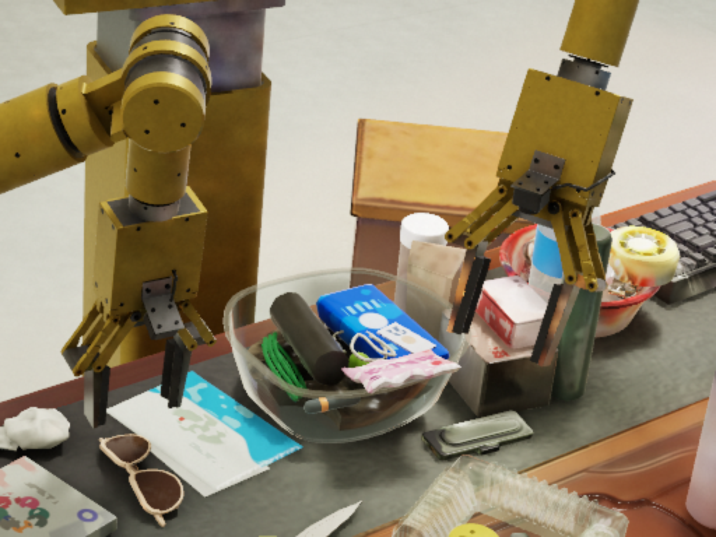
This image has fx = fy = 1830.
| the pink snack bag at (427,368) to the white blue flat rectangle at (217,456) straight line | 0.2 m. |
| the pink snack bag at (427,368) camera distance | 1.7 m. |
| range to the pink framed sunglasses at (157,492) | 1.6 m. |
